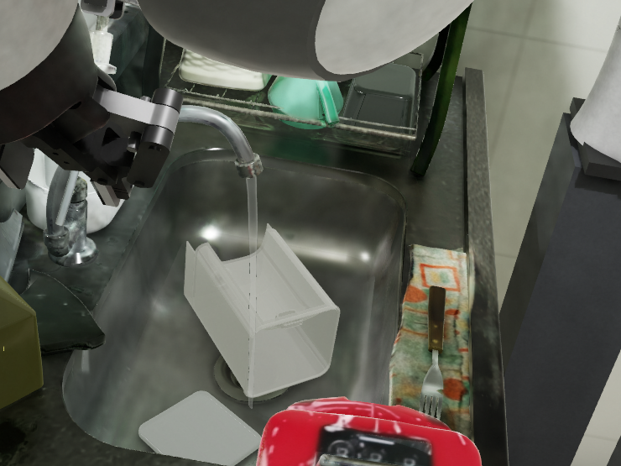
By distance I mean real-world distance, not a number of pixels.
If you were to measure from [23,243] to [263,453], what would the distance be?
634 mm

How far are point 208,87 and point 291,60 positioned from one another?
1.207 metres

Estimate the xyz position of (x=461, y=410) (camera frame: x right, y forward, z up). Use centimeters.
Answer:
(14.8, 86.8, -17.3)

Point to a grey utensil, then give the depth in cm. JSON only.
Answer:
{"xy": [2, 256], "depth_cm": 95.2}

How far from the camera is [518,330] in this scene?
120.6 cm

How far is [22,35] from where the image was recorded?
0.872 ft

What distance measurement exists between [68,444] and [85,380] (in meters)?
0.154

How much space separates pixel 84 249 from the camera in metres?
0.995

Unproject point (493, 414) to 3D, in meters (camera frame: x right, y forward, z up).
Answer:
(0.177, 0.858, -0.175)

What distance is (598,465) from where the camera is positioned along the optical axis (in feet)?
6.584

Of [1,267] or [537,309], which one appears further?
[537,309]

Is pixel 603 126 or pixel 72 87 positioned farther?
pixel 603 126

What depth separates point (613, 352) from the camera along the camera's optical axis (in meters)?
1.198

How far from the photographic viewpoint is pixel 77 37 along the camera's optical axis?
31.5cm

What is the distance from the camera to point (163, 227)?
119.2 centimetres

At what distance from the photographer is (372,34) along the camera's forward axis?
7.04 inches

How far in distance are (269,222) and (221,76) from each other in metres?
0.215

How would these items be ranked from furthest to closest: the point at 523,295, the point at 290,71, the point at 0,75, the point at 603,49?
1. the point at 603,49
2. the point at 523,295
3. the point at 0,75
4. the point at 290,71
